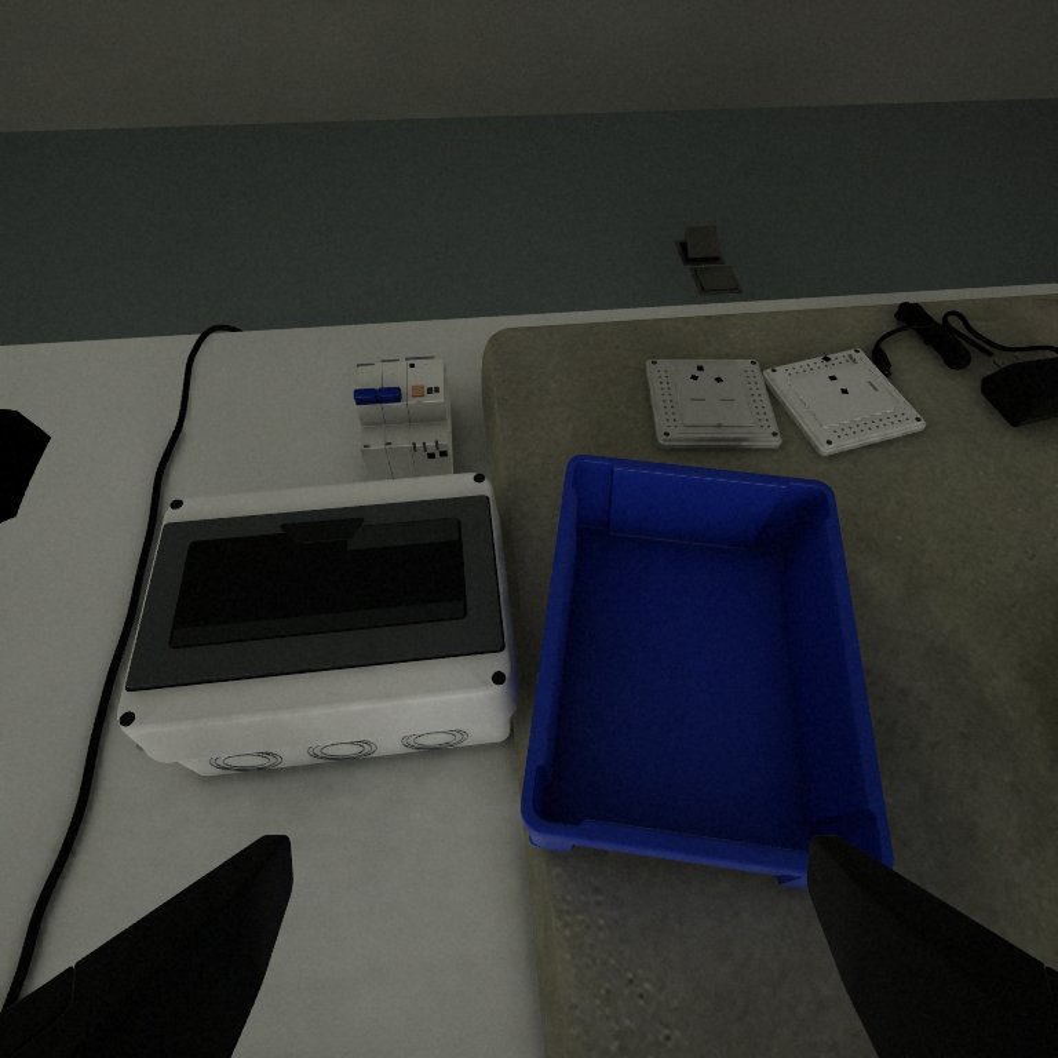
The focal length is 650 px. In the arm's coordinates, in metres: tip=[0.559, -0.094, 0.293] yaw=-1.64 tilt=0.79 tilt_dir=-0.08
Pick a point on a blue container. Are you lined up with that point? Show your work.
Blue container: at (693, 644)
Where the gripper would land if lowered straight down: (530, 936)
Offset right in the picture: about 0.090 m
Offset up in the picture: about 0.135 m
Picture right, in the arm's axes = (cos(yaw), sin(yaw)) = (cos(-1.64), sin(-1.64)) = (-0.069, -0.998)
Picture up, in the arm's axes = (-sin(yaw), cos(yaw)) = (0.998, -0.069)
Move = offset right * picture right + offset up * picture up = 0.090 * (-0.069, -0.998) + 0.135 * (0.998, -0.069) = (0.129, -0.099) m
Target = tip + move = (0.559, -0.094) + (0.129, -0.099) = (0.688, -0.193) m
Distance to move = sqrt(0.129^2 + (-0.099)^2) = 0.163 m
Lined up (within 0.02 m)? 0.163 >= 0.02, so no
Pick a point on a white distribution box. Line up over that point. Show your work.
White distribution box: at (336, 610)
Where the gripper would land if lowered straight down: (530, 936)
Offset right in the picture: about -0.102 m
Offset up in the picture: about 0.139 m
Picture right, in the arm's axes = (cos(yaw), sin(yaw)) = (cos(-1.64), sin(-1.64)) = (-0.069, -0.998)
Picture up, in the arm's axes = (-sin(yaw), cos(yaw)) = (0.998, -0.069)
Move = offset right * picture right + offset up * picture up = -0.102 * (-0.069, -0.998) + 0.139 * (0.998, -0.069) = (0.146, 0.092) m
Target = tip + move = (0.559, -0.094) + (0.146, 0.092) = (0.705, -0.002) m
Distance to move = sqrt(0.146^2 + 0.092^2) = 0.173 m
Lined up before the move (within 0.02 m)? 0.173 >= 0.02, so no
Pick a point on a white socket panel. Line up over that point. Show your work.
White socket panel: at (825, 412)
Where the gripper would land if lowered straight down: (530, 936)
Offset right in the picture: about 0.209 m
Offset up in the picture: about 0.311 m
Picture right, in the arm's axes = (cos(yaw), sin(yaw)) = (cos(-1.64), sin(-1.64)) = (-0.069, -0.998)
Picture up, in the arm's axes = (-sin(yaw), cos(yaw)) = (0.998, -0.069)
Move = offset right * picture right + offset up * picture up = 0.209 * (-0.069, -0.998) + 0.311 * (0.998, -0.069) = (0.296, -0.230) m
Target = tip + move = (0.559, -0.094) + (0.296, -0.230) = (0.855, -0.324) m
Distance to move = sqrt(0.296^2 + (-0.230)^2) = 0.375 m
Lined up before the move (within 0.02 m)? 0.375 >= 0.02, so no
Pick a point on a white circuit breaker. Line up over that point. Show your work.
White circuit breaker: at (394, 441)
Where the gripper would land if lowered straight down: (530, 936)
Offset right in the picture: about -0.098 m
Offset up in the picture: about 0.300 m
Picture right, in the arm's axes = (cos(yaw), sin(yaw)) = (cos(-1.64), sin(-1.64)) = (-0.069, -0.998)
Picture up, in the arm's axes = (-sin(yaw), cos(yaw)) = (0.998, -0.069)
Move = offset right * picture right + offset up * picture up = -0.098 * (-0.069, -0.998) + 0.300 * (0.998, -0.069) = (0.306, 0.077) m
Target = tip + move = (0.559, -0.094) + (0.306, 0.077) = (0.865, -0.017) m
Distance to move = sqrt(0.306^2 + 0.077^2) = 0.316 m
Lined up before the move (within 0.02 m)? 0.316 >= 0.02, so no
